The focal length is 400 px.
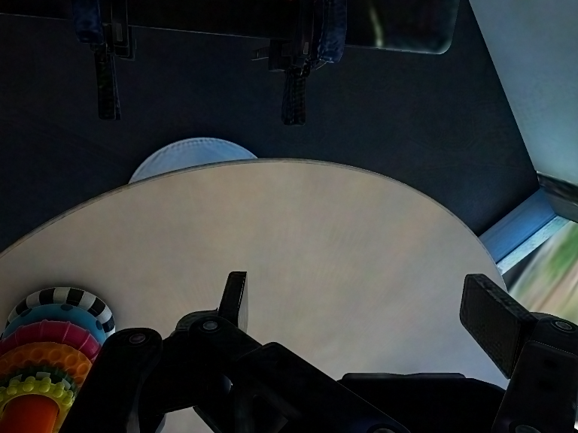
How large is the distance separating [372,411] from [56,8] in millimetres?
454

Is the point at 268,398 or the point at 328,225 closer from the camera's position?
the point at 268,398

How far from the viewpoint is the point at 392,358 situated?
611mm

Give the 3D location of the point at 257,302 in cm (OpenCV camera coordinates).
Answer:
(-4.0, 10.9, 50.6)

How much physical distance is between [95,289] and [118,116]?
21.1 centimetres

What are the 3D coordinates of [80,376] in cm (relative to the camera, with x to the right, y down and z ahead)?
(-19.0, 14.6, 36.4)

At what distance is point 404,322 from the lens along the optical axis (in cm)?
59.0

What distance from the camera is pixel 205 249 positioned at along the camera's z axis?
0.461m

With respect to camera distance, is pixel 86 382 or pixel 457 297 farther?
pixel 457 297

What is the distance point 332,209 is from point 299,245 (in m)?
0.060

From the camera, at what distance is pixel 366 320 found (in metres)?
0.568

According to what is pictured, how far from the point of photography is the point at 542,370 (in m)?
0.089

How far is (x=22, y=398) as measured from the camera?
0.327 metres

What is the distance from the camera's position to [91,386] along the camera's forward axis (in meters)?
0.086

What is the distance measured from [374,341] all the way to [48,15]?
1.825ft

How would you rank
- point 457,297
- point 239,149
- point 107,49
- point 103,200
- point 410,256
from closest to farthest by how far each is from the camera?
point 103,200, point 107,49, point 410,256, point 457,297, point 239,149

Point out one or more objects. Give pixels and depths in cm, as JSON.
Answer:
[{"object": "green ring", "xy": [30, 368], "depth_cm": 34.2}]

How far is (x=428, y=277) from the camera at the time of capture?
1.869 feet
